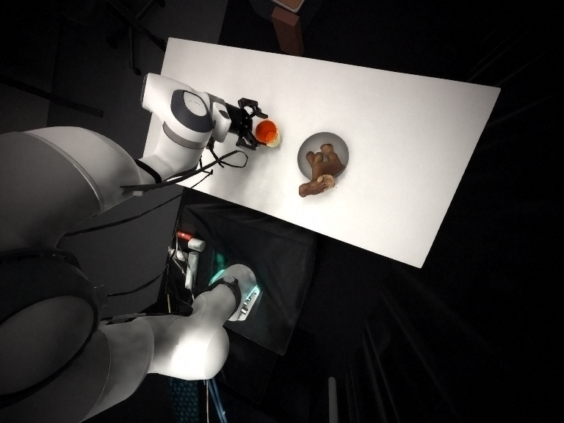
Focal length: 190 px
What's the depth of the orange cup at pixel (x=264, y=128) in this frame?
approximately 68.7 cm
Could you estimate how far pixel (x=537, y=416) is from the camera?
approximately 43.4 cm
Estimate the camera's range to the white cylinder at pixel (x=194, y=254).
approximately 76.5 cm
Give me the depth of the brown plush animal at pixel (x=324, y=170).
approximately 61.9 cm
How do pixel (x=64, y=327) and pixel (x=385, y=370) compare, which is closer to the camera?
pixel (x=64, y=327)
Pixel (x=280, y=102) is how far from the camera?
approximately 72.8 cm
